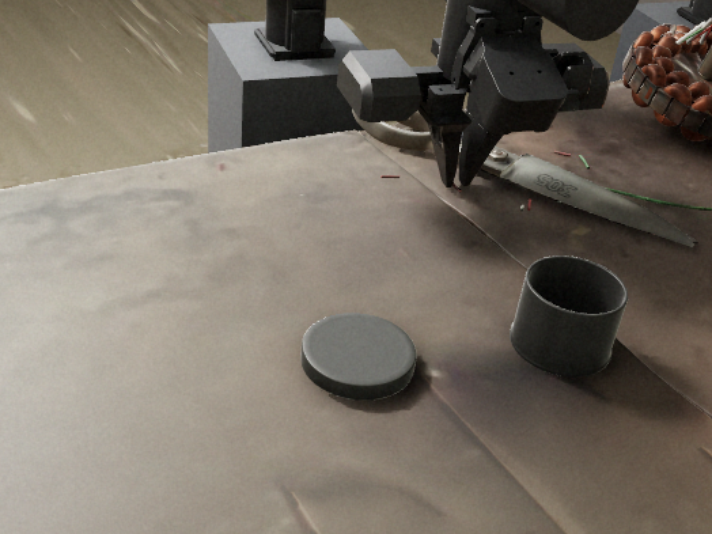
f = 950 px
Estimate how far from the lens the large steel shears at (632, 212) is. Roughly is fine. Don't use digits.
Seventy centimetres
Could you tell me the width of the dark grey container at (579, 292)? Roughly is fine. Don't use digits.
Six centimetres
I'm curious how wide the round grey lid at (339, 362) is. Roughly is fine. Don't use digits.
Six centimetres
